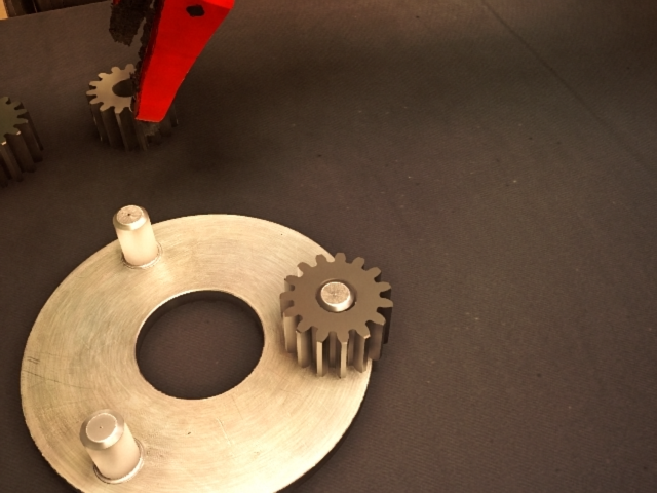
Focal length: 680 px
[request] Depth check: which is nearer the camera, the surface at (103, 491) or the surface at (378, 229)?
a. the surface at (103, 491) b. the surface at (378, 229)
[reply] a. the surface at (103, 491)
[request] Tell me the distance from the viewpoint to the silver carrier plate at (74, 407).
a. 12.8 cm b. 6.5 cm c. 3.3 cm d. 25.2 cm
[reply] d. 25.2 cm
[request] Not the pixel distance, the real one: how far is the silver carrier plate at (74, 407) from the surface at (103, 491)?
a. 5.7 cm b. 3.6 cm c. 2.2 cm
[reply] b. 3.6 cm
[request] the surface at (632, 12) or the surface at (591, 220) nearer to camera
a. the surface at (591, 220) b. the surface at (632, 12)
[reply] a. the surface at (591, 220)
[request] What distance is there between the surface at (477, 330) and the surface at (632, 12)?
a. 28.0 cm b. 54.6 cm
[reply] a. 28.0 cm
[request] Find the depth of the surface at (28, 60).
a. 8.1 cm b. 40.6 cm c. 13.8 cm d. 23.7 cm
[reply] b. 40.6 cm
[request] How far back from the lens is the surface at (175, 299)?
a. 28.6 cm b. 100.0 cm c. 53.5 cm
[reply] a. 28.6 cm
[request] Please verify whether the lens is less than 20 cm from the surface at (477, 330).
a. No b. Yes
[reply] a. No
